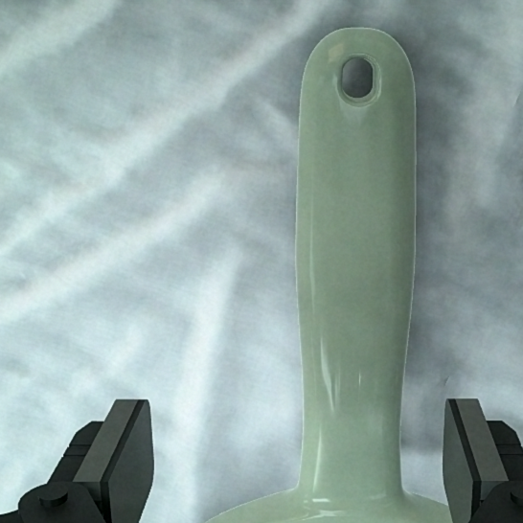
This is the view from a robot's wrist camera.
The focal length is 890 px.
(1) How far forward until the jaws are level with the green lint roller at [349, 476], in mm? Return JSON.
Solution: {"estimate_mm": 15}
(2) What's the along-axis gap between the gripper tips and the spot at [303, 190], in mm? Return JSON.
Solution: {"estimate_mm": 31}
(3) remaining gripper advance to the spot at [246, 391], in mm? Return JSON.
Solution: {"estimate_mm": 60}
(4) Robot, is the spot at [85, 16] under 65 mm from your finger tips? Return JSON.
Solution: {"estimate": false}
